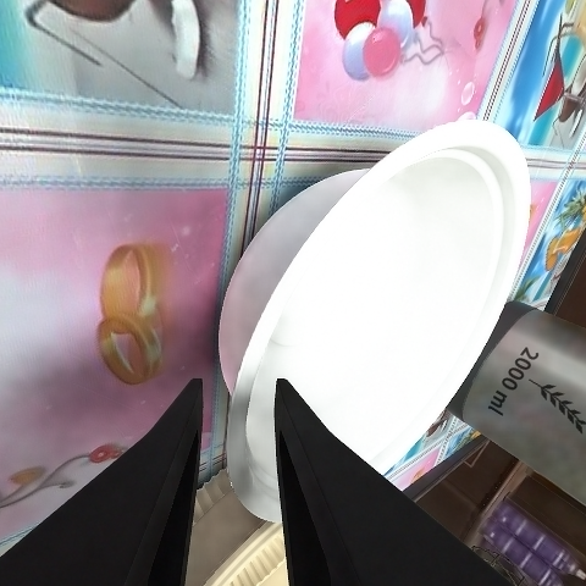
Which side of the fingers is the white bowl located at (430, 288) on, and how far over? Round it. 10 cm right
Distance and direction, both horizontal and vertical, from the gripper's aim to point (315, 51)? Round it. 3 cm right, 9 cm up
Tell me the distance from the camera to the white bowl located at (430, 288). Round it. Around 19 cm
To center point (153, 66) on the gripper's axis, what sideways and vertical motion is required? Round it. 2 cm left, 9 cm up
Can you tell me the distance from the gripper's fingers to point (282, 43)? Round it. Around 11 cm
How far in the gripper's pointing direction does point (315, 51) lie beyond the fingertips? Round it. Around 6 cm
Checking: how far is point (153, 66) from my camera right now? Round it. Around 10 cm
